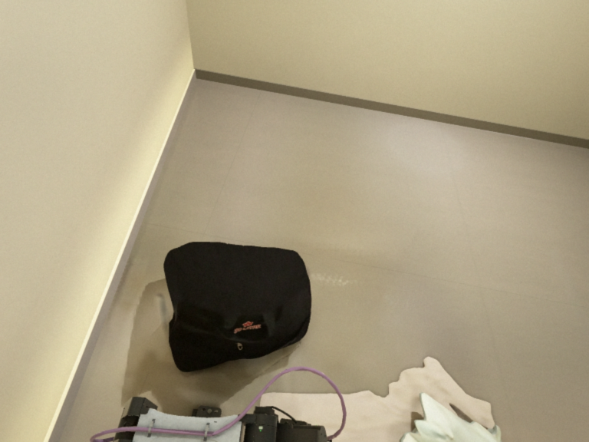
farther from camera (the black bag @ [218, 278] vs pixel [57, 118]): The black bag @ [218, 278]
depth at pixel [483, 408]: 42.1 inches
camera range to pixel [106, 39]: 39.0 inches
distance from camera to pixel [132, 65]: 46.4 inches
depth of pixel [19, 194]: 27.1 inches
